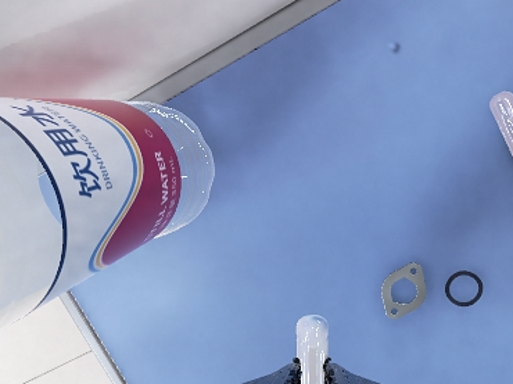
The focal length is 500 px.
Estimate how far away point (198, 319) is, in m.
0.261
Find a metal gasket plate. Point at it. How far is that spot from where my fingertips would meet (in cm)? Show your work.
Where the fingertips would meet: pixel (313, 376), depth: about 20.0 cm
Metal gasket plate: pixel (419, 280), depth: about 24.1 cm
Ahead = object depth - fingertip depth = 24.1 - 20.0 = 4.1 cm
Right of the fingertips: about 5.1 cm
Down from the fingertips: about -3.2 cm
Distance = sqrt(ahead^2 + right^2 + down^2) = sqrt(4.1^2 + 5.1^2 + (-3.2)^2) = 7.3 cm
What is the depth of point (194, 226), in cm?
25.1
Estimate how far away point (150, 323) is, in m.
0.265
